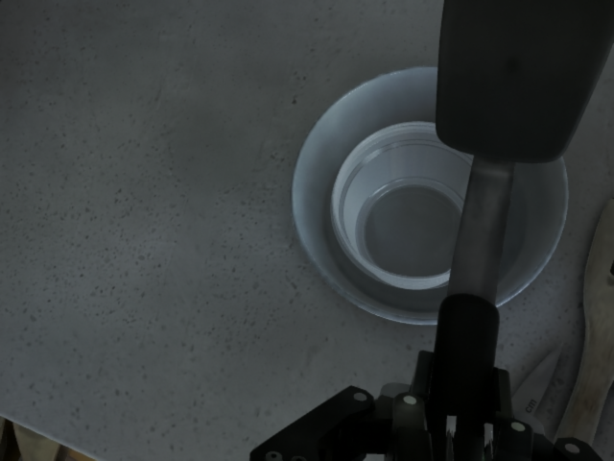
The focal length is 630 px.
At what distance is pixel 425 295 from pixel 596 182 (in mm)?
153

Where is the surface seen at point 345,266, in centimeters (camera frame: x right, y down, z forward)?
(2.8, 2.6, 46.0)

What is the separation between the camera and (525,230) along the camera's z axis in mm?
444

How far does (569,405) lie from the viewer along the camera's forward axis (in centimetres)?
41.1

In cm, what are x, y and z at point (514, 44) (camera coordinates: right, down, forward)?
(9.4, -8.4, 28.5)

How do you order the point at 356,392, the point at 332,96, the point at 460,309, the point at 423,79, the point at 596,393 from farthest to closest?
the point at 332,96 → the point at 423,79 → the point at 596,393 → the point at 460,309 → the point at 356,392

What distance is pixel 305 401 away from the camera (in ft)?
1.468

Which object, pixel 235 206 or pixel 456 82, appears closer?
pixel 456 82

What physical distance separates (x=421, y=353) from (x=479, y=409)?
0.032 meters

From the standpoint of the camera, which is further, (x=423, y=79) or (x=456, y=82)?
(x=423, y=79)

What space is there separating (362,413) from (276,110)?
336 millimetres

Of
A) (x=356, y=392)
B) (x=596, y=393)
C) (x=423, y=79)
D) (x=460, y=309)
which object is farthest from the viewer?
(x=423, y=79)

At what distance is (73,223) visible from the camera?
515mm

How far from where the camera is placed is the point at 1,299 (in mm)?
505

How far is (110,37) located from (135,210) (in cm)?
16.9

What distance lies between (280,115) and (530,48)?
0.264 metres

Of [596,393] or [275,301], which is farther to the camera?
[275,301]

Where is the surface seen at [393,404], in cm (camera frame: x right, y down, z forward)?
(3.3, 6.6, 23.7)

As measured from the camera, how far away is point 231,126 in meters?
0.521

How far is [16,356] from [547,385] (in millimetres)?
392

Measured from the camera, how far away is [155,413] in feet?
1.510

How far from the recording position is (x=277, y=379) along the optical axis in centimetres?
45.5

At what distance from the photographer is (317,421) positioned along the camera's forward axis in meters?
0.221
